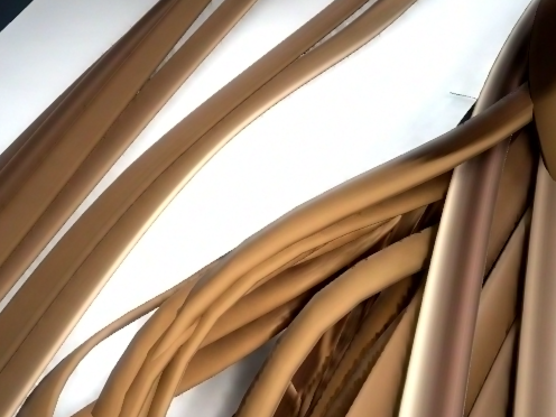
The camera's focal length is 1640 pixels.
> the point at 286,239 vs the point at 407,27, which is further away
Reply in plain English.
Of the point at 286,239 and the point at 407,27, the one with the larger depth is the point at 407,27.
> Depth estimate for the long brown strip located at 472,130, please. Reply in plain English.
Along the camera's viewing axis, the long brown strip located at 472,130 is 51.9cm out.
> Please tell me the depth of the point at 494,270 as seen from the camera. Reply in plain English.
Seen from the camera, the point at 494,270 lies at a depth of 47.2cm.
> The point at 330,374 — depth? Reply in plain English.
Along the camera's viewing axis, the point at 330,374 is 50.9cm out.
> From where this photo was taken, how far away is the point at 260,373? Reply in plain English.
The point at 260,373 sits 48.9cm from the camera.
> Estimate depth: the point at 474,135. Reply in plain English.
Measured from the camera, the point at 474,135 is 51.6cm away.
